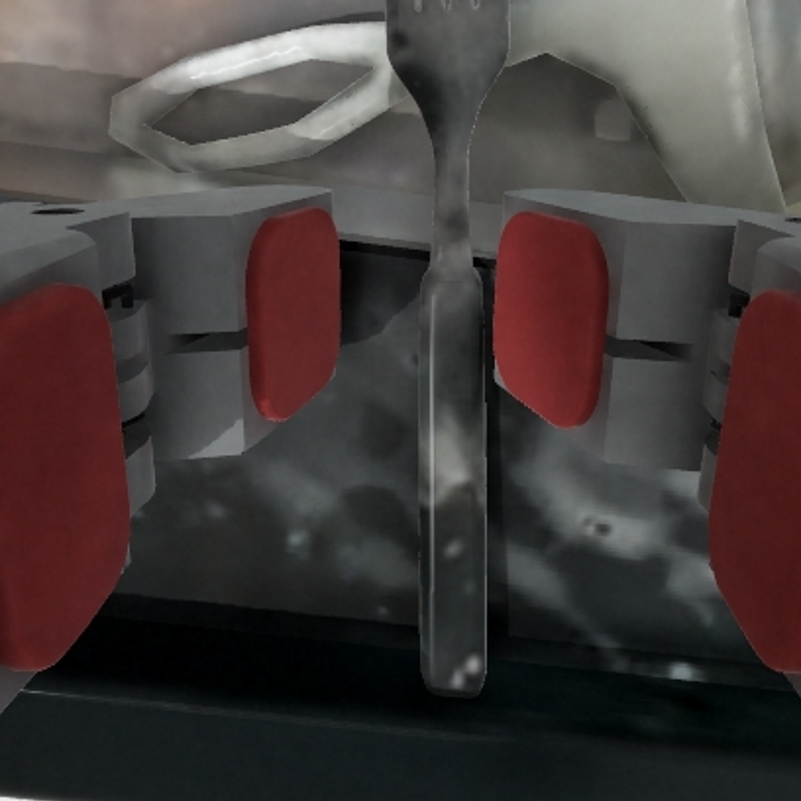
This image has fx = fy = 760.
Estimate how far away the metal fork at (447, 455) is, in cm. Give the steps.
Physical size ~ 14.0 cm
Endpoints: (447, 10), (447, 696)
Apparent size = 696 - 10 = 686 px
Depth = focal length * physical size / apparent size = 760 * 14.0 / 686 = 15.5 cm
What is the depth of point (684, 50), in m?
0.158
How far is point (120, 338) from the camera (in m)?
0.091
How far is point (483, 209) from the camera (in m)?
0.199
